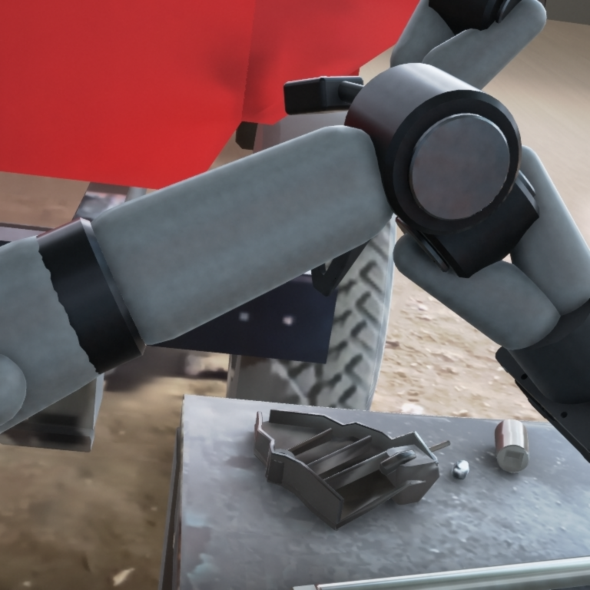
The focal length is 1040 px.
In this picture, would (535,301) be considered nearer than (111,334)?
No

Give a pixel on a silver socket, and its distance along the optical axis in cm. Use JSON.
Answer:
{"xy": [509, 451], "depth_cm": 72.4}

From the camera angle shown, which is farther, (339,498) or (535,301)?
(339,498)

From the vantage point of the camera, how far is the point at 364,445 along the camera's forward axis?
0.672 metres

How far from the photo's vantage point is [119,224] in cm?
42.0

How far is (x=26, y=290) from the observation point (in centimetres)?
40.5

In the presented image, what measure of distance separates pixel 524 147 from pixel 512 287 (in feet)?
0.227

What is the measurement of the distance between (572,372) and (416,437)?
184mm

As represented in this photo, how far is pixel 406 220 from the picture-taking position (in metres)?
0.441

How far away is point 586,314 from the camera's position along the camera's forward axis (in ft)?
1.603

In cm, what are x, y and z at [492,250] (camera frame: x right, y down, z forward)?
(9.3, -2.1, 48.9)

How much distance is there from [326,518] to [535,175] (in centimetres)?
25.3

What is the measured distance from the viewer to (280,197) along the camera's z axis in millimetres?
423

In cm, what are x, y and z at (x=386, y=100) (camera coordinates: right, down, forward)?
(3.9, -8.3, 44.3)

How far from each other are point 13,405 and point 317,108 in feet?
1.202

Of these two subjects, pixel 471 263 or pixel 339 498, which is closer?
pixel 471 263

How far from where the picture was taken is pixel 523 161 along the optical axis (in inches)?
19.52

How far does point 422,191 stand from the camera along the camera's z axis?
0.431 metres
